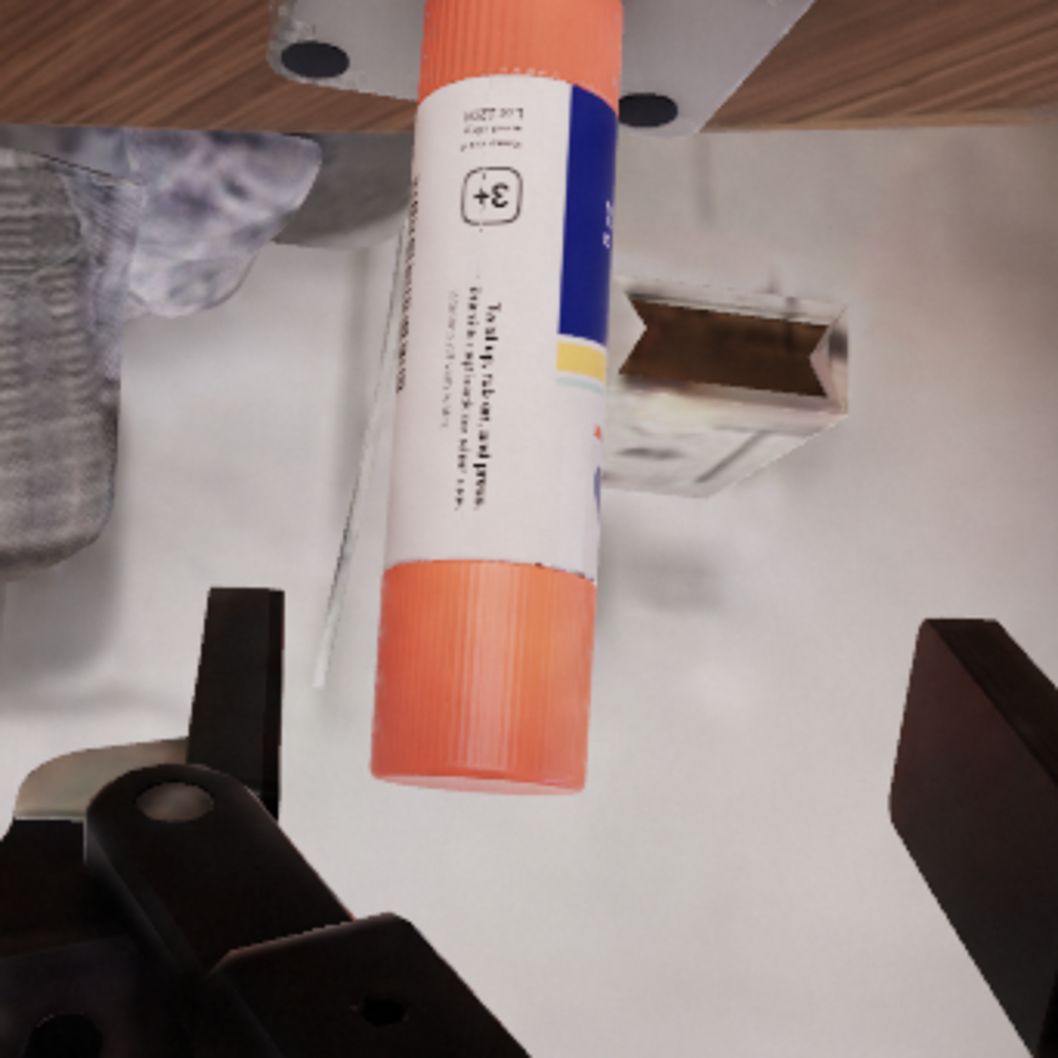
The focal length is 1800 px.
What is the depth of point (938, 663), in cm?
16.0
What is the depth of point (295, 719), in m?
2.13
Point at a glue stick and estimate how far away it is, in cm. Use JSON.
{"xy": [487, 261], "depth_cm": 22.0}
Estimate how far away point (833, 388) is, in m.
1.90
